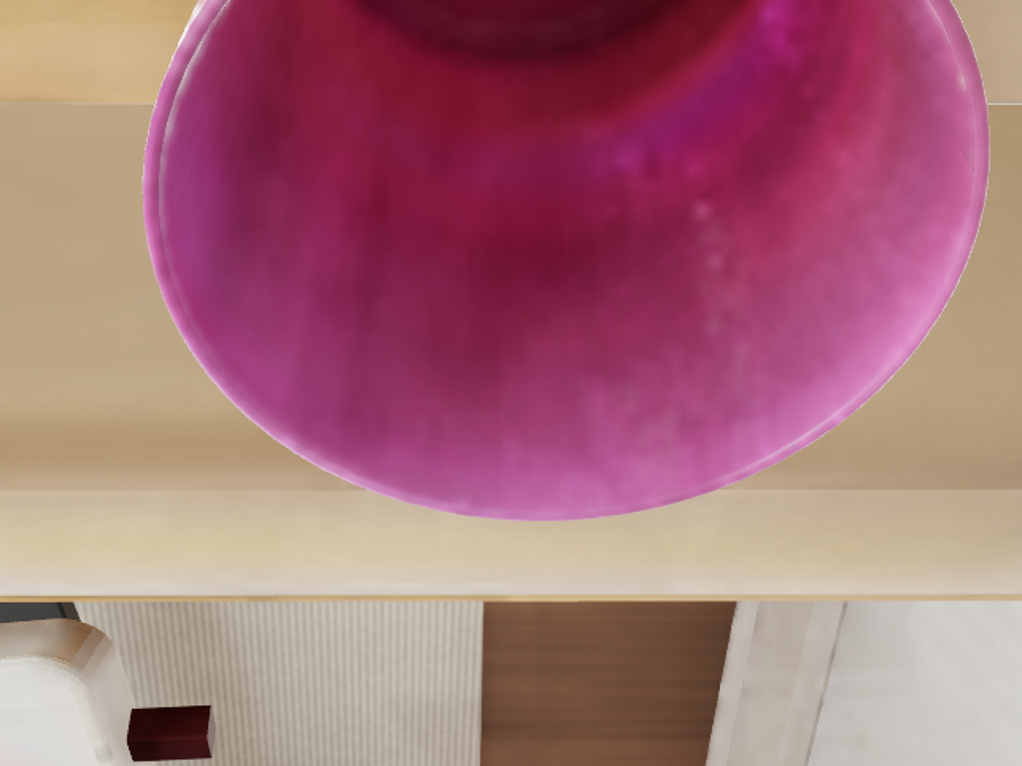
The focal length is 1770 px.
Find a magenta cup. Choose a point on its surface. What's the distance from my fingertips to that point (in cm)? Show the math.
Where the fingertips would meet: pixel (494, 435), depth ≈ 14.7 cm
Magenta cup: pixel (711, 269), depth ≈ 19.9 cm
Ahead = object depth - fingertip depth = 19.9 - 14.7 = 5.2 cm
Right of the fingertips ≈ 2.7 cm
Down from the fingertips ≈ -1.6 cm
Distance = √(ahead² + right² + down²) = √(5.2² + 2.7² + (-1.6)²) = 6.1 cm
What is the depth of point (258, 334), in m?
0.180
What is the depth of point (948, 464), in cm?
38.5
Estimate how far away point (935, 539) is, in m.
0.379
